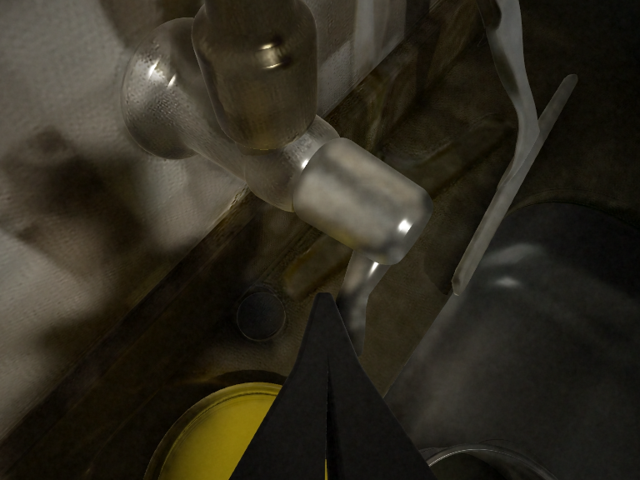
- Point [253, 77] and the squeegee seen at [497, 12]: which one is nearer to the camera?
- point [253, 77]
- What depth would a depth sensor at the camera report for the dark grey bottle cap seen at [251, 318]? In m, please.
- 0.239 metres
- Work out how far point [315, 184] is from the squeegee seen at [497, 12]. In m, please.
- 0.173 metres
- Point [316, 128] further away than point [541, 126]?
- no
